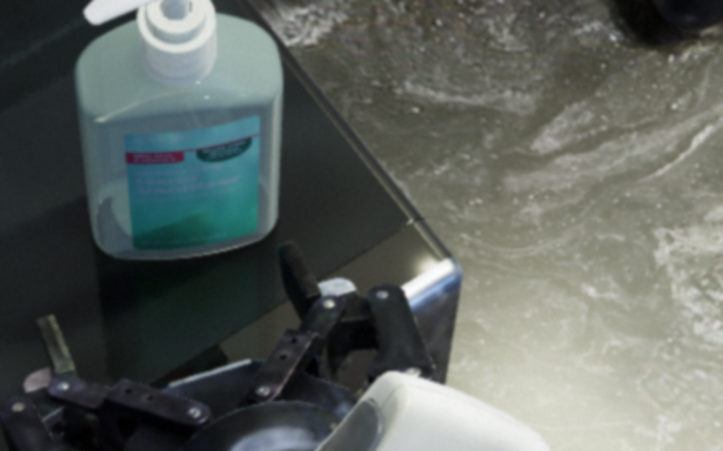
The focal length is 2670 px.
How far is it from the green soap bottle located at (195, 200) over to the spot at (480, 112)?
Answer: Around 0.50m.
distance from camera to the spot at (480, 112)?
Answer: About 1.50m from the camera.
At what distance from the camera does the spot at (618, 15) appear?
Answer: The camera is 1.54m from the spot at (618, 15).
